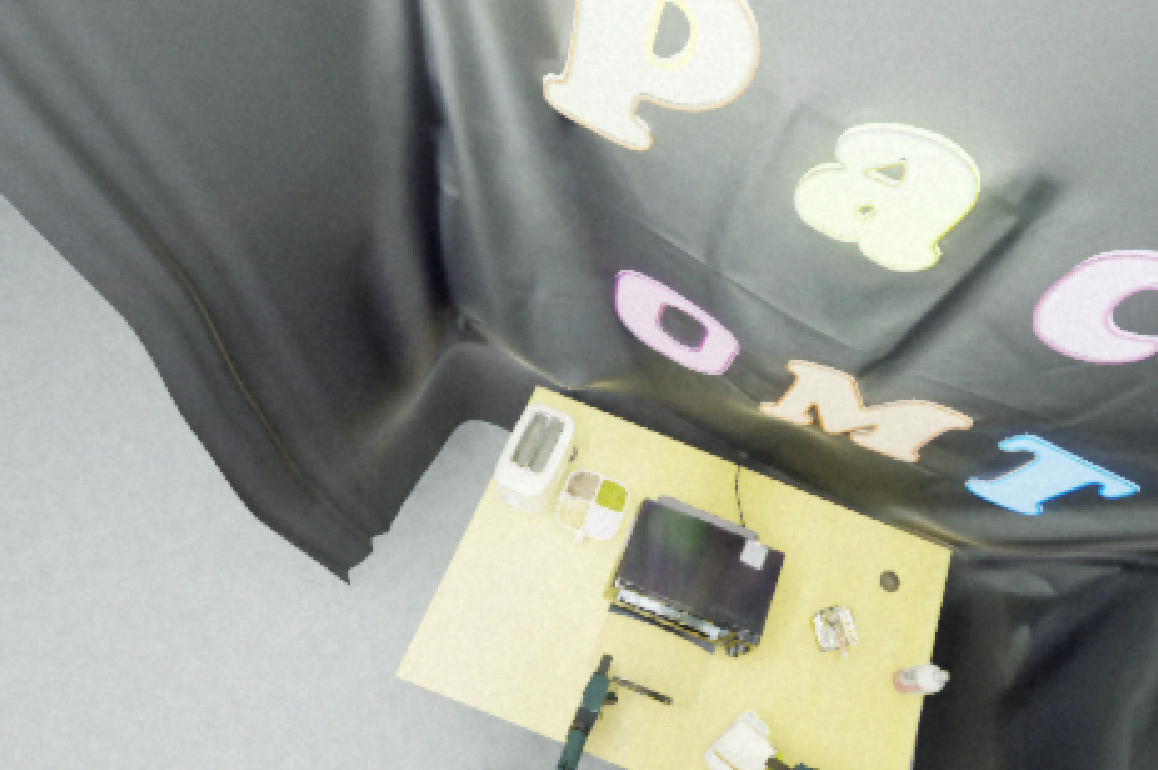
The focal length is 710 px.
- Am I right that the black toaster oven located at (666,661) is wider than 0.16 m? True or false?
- true
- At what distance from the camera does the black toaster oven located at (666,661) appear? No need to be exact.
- 1.7 m
